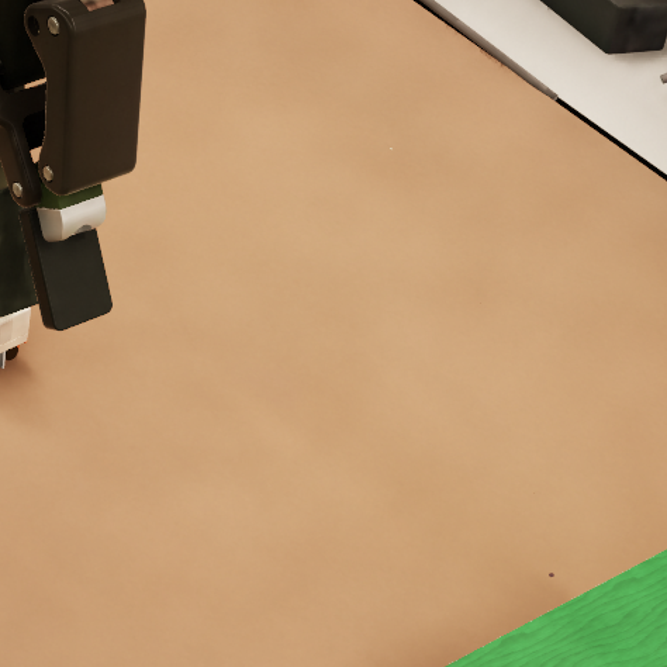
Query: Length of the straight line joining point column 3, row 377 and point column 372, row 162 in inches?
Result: 11.3
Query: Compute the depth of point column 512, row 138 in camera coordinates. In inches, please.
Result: 54.6
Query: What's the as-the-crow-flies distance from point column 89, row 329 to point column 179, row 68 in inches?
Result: 9.7
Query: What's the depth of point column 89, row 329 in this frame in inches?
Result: 47.1
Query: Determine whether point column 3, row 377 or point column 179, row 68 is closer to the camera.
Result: point column 3, row 377
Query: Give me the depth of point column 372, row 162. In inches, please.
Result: 52.9
